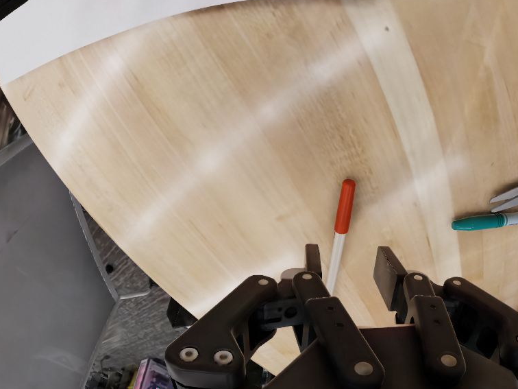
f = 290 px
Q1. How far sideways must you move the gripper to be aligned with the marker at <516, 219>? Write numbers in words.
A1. Right: six inches.

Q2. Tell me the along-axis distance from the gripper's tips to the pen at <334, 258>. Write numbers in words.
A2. Two inches.

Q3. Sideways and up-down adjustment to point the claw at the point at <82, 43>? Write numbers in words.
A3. Left: seven inches; up: six inches.

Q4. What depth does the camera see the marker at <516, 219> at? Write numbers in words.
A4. Eight inches.

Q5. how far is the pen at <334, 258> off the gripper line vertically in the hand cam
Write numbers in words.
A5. Down: one inch.

